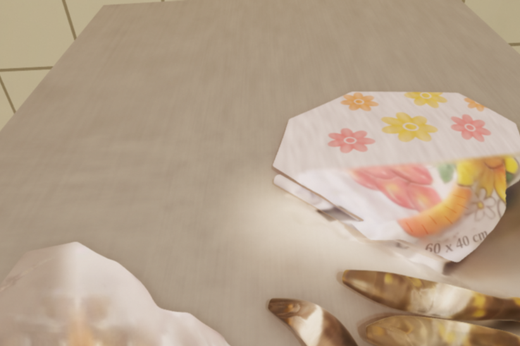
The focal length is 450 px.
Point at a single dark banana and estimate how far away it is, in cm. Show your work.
Position in the image: (329, 330)
Opposite edges: (305, 344), (335, 316)
Apparent size = √((335 − 305)² + (344 − 316)²) = 41 px
True size ≈ 3.5 cm
Depth = focal length × true size / apparent size = 450 × 3.5 / 41 = 38.4 cm
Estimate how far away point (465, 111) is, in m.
0.656
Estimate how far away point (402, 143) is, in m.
0.572
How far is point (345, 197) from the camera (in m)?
0.519
